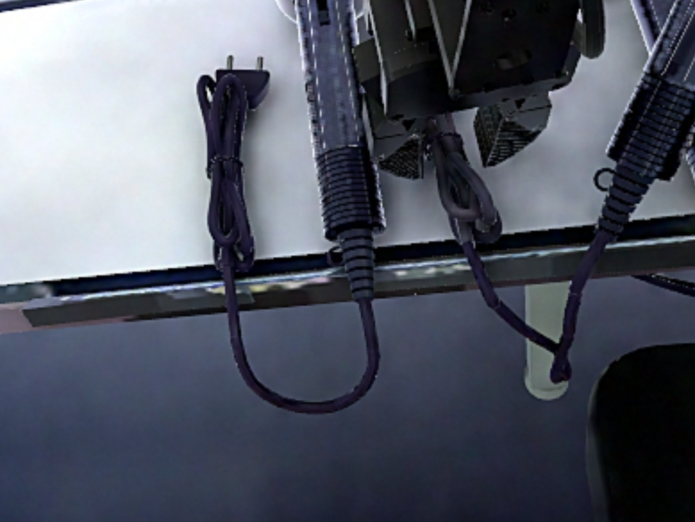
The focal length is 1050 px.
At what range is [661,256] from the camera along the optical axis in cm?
55.9

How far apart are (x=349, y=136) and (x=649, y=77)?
0.501 ft

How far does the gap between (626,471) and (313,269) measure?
0.499 metres

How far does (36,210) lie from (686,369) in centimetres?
64.0

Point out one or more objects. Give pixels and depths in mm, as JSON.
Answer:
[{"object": "bundled power cord", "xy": [461, 199], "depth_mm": 562}]

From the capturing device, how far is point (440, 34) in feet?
1.285

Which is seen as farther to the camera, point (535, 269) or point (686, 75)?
point (535, 269)

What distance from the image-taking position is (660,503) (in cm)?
94.5

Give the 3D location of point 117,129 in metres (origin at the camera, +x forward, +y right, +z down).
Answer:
(0.655, -0.147, -0.084)

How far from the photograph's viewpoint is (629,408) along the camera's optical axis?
3.267ft

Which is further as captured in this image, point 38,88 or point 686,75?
point 38,88

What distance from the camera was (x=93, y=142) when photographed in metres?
0.652

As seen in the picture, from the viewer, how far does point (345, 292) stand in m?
0.583

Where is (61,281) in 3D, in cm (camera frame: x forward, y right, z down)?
(59.5, -16.6, 1.2)

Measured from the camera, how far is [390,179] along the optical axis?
601 mm

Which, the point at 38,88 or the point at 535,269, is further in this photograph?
the point at 38,88

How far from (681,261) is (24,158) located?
393 millimetres

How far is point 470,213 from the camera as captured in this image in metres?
0.549
